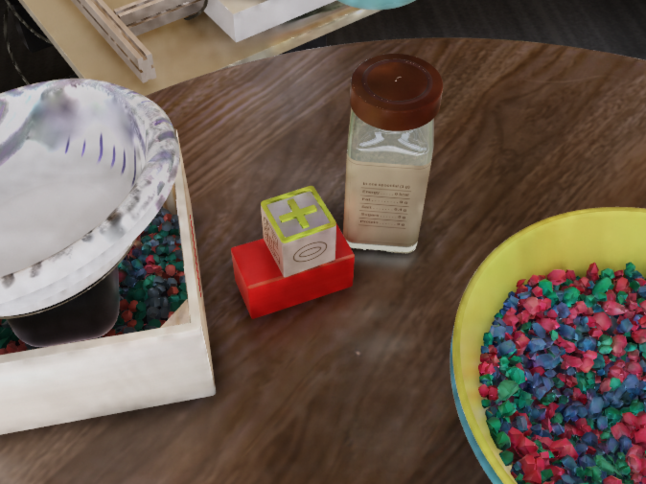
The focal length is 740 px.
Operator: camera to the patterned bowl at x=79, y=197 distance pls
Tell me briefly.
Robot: Roughly 36.8 centimetres from the viewpoint.
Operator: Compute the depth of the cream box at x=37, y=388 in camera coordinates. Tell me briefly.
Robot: Estimated at 32.8 centimetres.
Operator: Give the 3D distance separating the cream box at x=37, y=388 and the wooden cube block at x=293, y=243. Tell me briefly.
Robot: About 13.3 centimetres apart.
